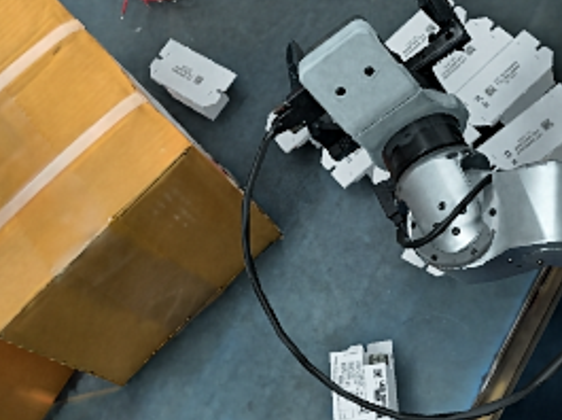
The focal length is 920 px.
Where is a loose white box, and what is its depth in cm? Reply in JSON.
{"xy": [194, 81], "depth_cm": 79.5}
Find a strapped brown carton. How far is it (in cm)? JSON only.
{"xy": [75, 141], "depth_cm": 63.0}
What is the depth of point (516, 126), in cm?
68.4
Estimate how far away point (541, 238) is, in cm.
47.4
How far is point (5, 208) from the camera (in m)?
0.625
